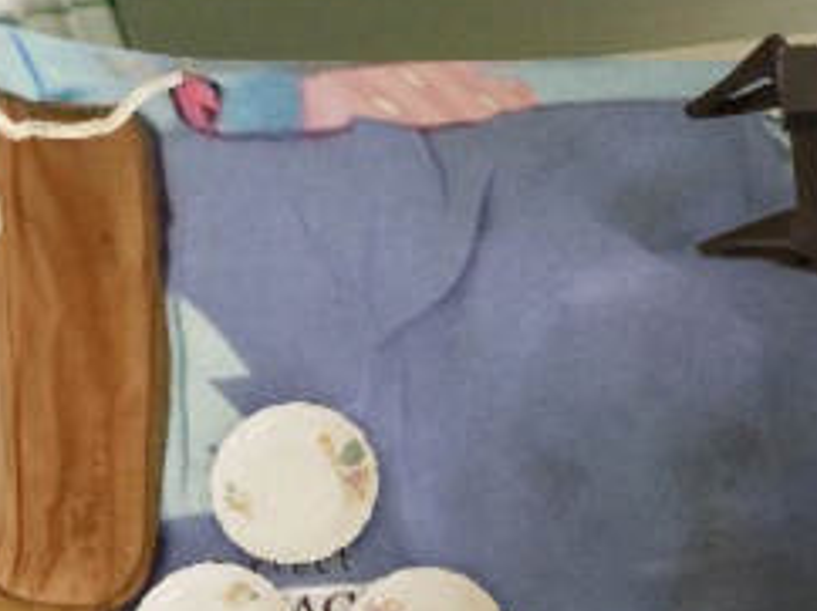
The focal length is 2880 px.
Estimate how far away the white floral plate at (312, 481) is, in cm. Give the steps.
Real span: about 11.4 cm
Edges: (209, 482), (377, 482)
Apparent span = 377 - 209 = 168 px
Depth = focal length * real span / apparent span = 2880 * 11.4 / 168 = 195.4 cm
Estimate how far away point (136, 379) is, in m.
1.982
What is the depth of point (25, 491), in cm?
194.5
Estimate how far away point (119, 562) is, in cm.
195.0
